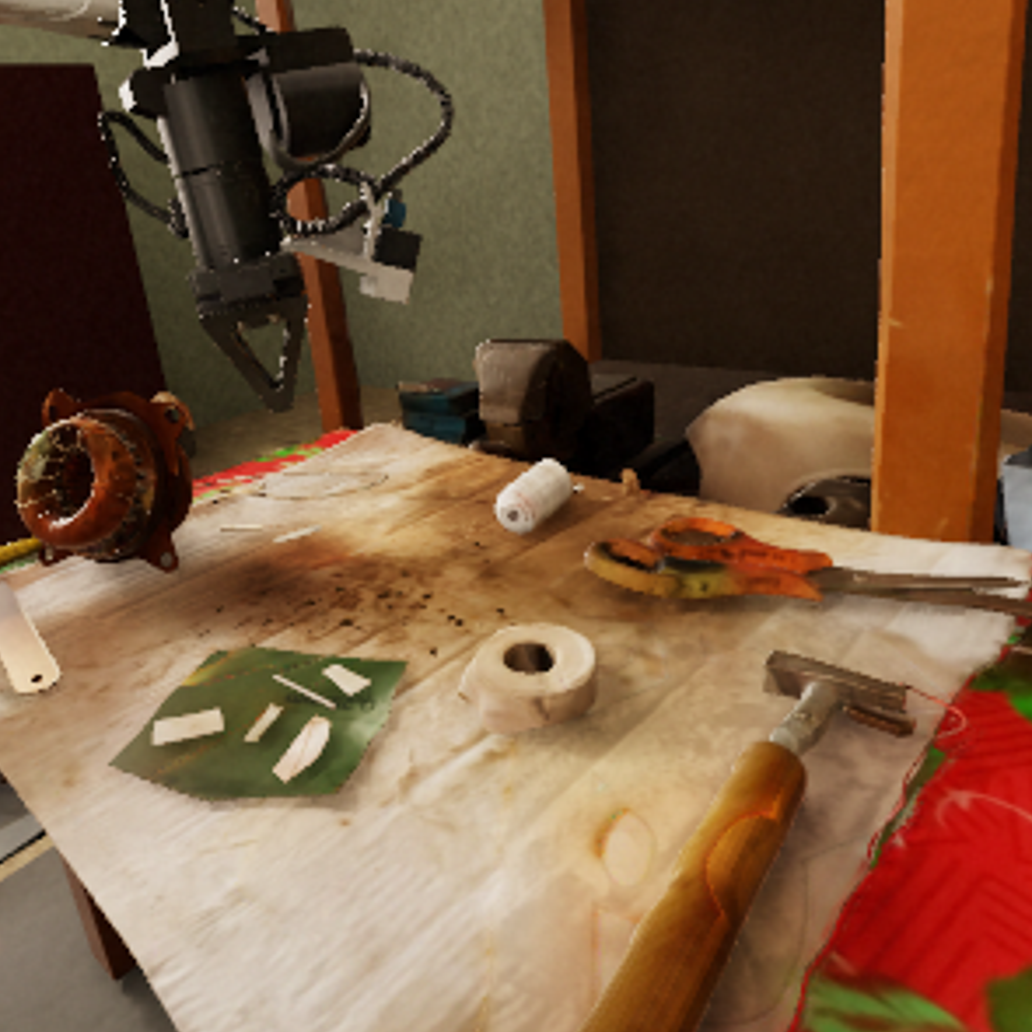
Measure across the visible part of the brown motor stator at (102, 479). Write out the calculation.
True size: about 10.9 cm
Opposite edges: (18, 476), (191, 483)
Apparent size = sqrt((191 - 18)^2 + (483 - 476)^2) = 173 px
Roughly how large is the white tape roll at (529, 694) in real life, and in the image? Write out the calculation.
True size: about 6.2 cm
Opposite edges: (459, 689), (594, 666)
Apparent size = sqrt((594 - 459)^2 + (689 - 666)^2) = 137 px
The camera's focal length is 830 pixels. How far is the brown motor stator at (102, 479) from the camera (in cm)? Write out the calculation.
Depth = focal length * true size / apparent size = 830 * 10.9 / 173 = 52.3 cm
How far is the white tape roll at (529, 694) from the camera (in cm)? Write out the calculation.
Depth = focal length * true size / apparent size = 830 * 6.2 / 137 = 37.6 cm
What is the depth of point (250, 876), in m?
0.299
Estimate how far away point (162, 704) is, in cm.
40.3
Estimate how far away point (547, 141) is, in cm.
176.0
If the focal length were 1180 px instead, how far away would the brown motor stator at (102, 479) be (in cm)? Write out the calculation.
Depth = focal length * true size / apparent size = 1180 * 10.9 / 173 = 74.3 cm
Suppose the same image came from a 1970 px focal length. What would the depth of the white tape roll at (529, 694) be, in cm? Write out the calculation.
Depth = focal length * true size / apparent size = 1970 * 6.2 / 137 = 89.2 cm
